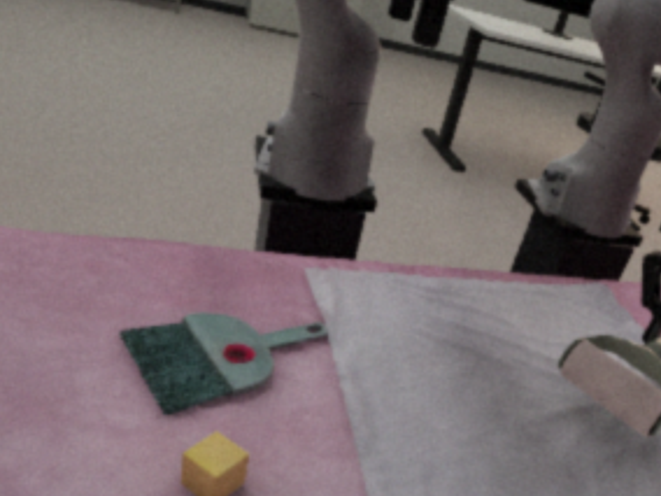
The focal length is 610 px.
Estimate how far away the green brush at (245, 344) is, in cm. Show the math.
Actual size ≈ 18.3 cm
Endpoints: (142, 373), (323, 323)
Size in the image = √((323 − 142)² + (373 − 323)²) = 188 px
Distance = focal length × actual size ÷ size in the image = 610 × 18.3 ÷ 188 = 59.4 cm
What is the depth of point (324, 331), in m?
0.632
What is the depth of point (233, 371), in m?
0.543
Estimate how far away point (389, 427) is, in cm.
54.6
